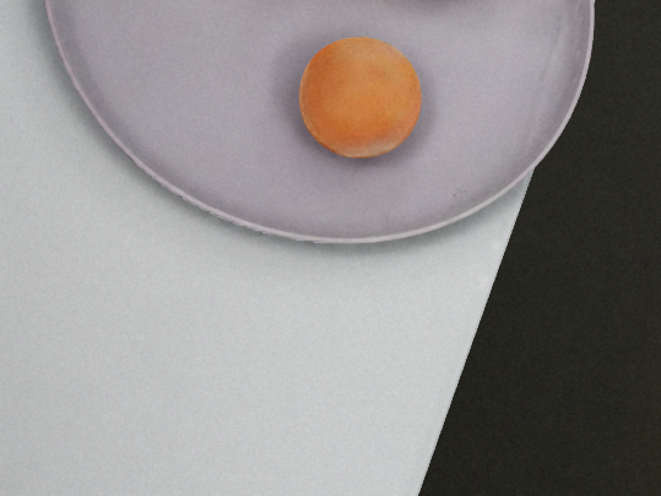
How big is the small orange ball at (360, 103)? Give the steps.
Physical size ≈ 5.9 cm
Edge pixels: (360, 36), (360, 158)
Size in the image = 158 - 36 = 122 px
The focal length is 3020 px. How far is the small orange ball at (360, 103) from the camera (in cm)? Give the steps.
Distance = focal length * physical size / size in the image = 3020 * 5.9 / 122 = 146.0 cm
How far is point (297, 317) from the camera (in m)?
1.417
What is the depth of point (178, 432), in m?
1.379
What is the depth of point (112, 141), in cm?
142.6
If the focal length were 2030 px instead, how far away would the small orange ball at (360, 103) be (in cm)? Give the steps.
Distance = focal length * physical size / size in the image = 2030 * 5.9 / 122 = 98.2 cm
